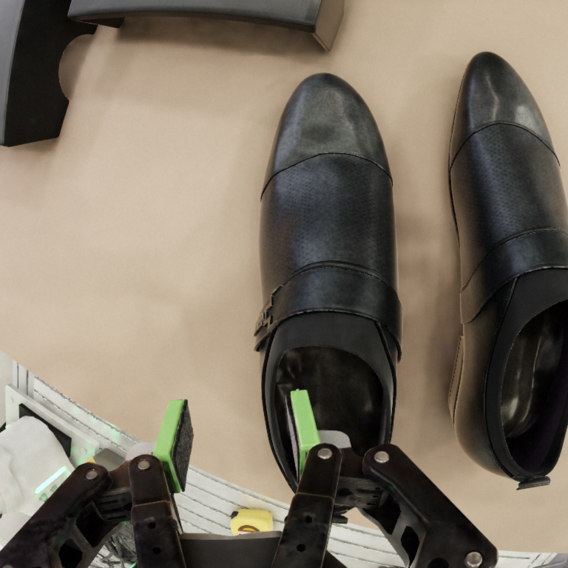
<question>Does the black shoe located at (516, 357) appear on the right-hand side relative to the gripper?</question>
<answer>Yes</answer>
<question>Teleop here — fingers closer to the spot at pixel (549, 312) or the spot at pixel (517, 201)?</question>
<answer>The spot at pixel (517, 201)</answer>
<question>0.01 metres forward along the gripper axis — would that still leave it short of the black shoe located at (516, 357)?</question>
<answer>Yes</answer>
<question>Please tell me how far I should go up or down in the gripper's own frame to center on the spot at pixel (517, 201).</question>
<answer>Up 0.101 metres</answer>
